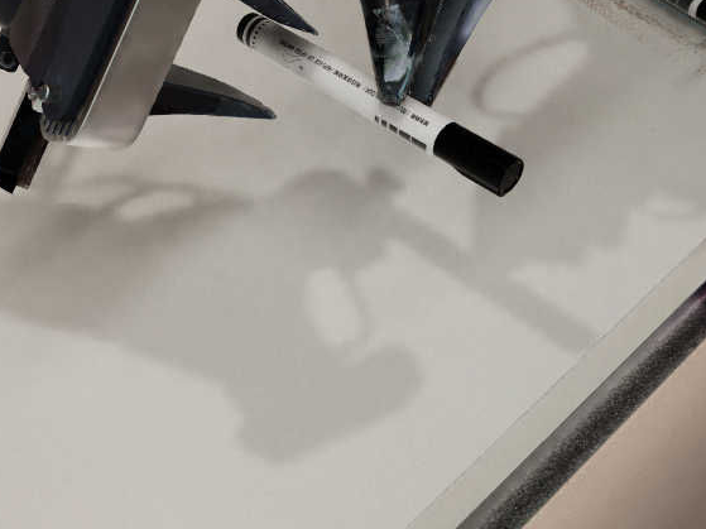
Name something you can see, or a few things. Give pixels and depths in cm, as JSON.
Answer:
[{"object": "whiteboard marker", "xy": [313, 71], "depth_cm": 45.0}]

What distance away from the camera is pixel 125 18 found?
32.6cm

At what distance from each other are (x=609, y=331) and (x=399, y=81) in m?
0.14

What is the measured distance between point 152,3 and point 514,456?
225 mm

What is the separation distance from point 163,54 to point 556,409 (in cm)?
21.6

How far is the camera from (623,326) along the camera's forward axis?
47.6 centimetres

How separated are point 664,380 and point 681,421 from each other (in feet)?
0.06

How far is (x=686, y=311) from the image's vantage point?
0.48 m

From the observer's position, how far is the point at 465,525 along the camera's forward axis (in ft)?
1.39

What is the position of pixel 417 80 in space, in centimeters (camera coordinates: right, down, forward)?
(2.6, -7.4, 44.3)

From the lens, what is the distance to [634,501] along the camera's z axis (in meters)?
0.42

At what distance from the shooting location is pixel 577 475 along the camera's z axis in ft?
1.42

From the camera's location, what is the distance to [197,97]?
1.413 ft

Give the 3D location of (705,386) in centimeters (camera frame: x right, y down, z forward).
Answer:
(13.8, 4.7, 45.5)

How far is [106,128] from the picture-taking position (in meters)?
0.34
